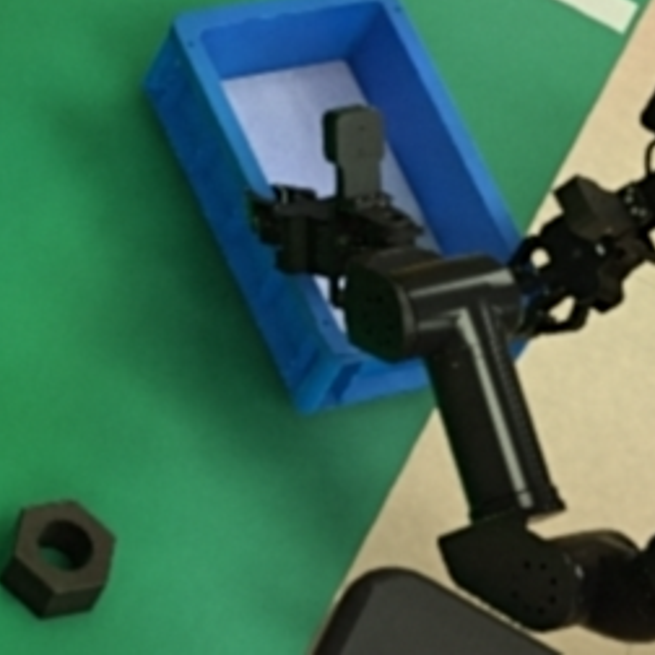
The blue bin seen at column 198, row 37 lies at roughly four hundred forty-seven centimetres from the camera.
The real-world width of the black hexagonal nut is close to ten centimetres.
The distance from the camera to the black hexagonal nut is four hundred fifteen centimetres.
